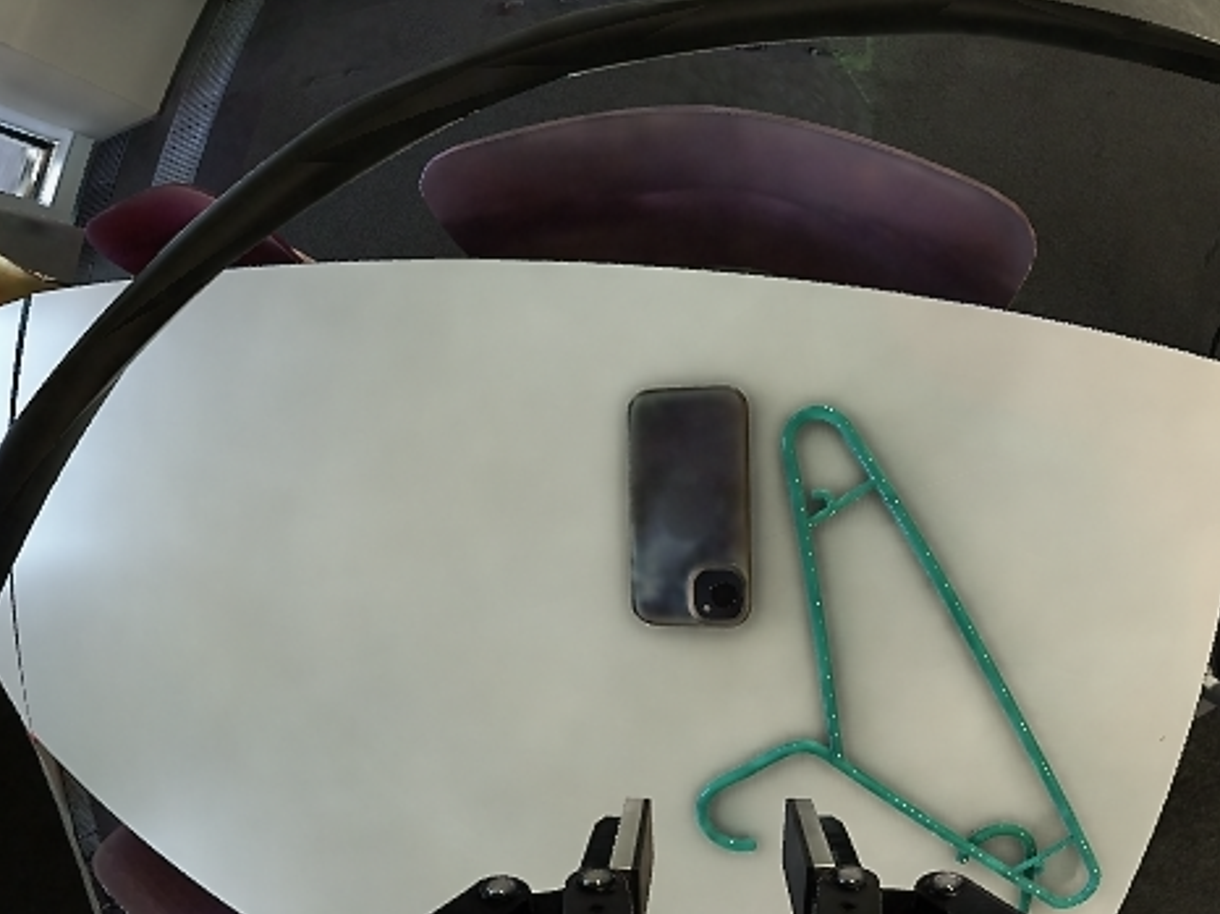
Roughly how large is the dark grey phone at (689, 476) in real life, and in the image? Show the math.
Real span ≈ 15.2 cm
Edge pixels: (689, 387), (689, 625)
Apparent span = 625 - 387 = 238 px
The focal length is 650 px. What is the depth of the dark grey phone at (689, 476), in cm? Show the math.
Distance = focal length × real span / apparent span = 650 × 15.2 / 238 = 41.5 cm
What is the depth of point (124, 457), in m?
0.538
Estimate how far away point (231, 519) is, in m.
0.499
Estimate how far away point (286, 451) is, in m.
0.483
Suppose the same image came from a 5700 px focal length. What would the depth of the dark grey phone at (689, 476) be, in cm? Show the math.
Distance = focal length × real span / apparent span = 5700 × 15.2 / 238 = 364.0 cm
